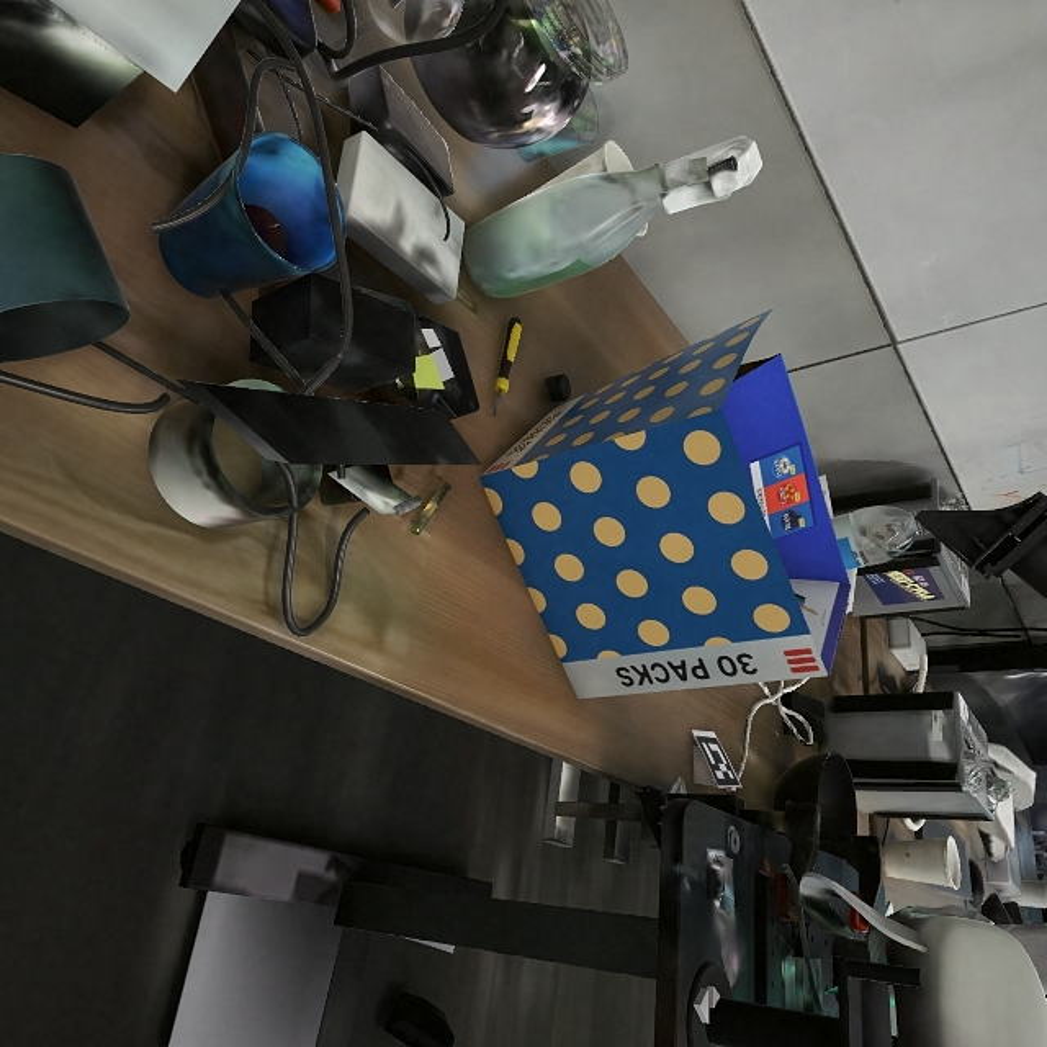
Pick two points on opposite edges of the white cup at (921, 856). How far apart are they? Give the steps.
Real size ~ 7.0 cm
Opposite edges: (921, 839), (921, 881)
Size in pixels = 881 - 839 = 42 px
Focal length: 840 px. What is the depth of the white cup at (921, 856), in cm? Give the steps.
Distance = focal length * real size / size in pixels = 840 * 7.0 / 42 = 140.0 cm
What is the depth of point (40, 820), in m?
0.951
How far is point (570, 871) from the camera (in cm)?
175.5
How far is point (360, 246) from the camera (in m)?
0.644
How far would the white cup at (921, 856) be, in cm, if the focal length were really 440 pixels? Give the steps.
Distance = focal length * real size / size in pixels = 440 * 7.0 / 42 = 73.3 cm
